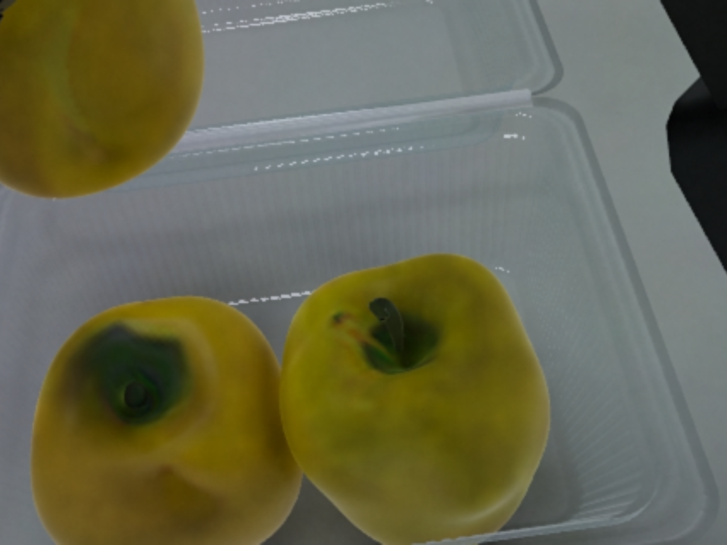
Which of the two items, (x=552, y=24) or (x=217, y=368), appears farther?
(x=552, y=24)

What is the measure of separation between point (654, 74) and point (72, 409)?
12.28 inches

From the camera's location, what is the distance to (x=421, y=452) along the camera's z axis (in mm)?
249

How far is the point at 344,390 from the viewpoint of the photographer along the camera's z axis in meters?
0.258

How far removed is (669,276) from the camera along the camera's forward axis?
1.241 feet

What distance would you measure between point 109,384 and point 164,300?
0.093ft

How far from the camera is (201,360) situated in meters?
0.276

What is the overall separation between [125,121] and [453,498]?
0.423ft

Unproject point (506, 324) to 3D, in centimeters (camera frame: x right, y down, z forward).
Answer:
(3.9, 1.4, 26.8)

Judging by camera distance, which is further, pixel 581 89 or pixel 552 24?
pixel 552 24

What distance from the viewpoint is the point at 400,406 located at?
0.250 metres

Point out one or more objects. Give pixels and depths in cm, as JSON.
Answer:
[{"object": "yellow pepper", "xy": [383, 372], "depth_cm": 26.7}]

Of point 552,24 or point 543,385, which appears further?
point 552,24

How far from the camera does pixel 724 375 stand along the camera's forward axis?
1.136 ft

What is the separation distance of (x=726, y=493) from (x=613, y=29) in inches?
9.95

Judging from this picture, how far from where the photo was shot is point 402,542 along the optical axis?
285 mm

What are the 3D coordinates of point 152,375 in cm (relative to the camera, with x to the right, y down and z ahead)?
(-5.9, 2.9, 27.9)

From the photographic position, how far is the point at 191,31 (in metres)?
0.271
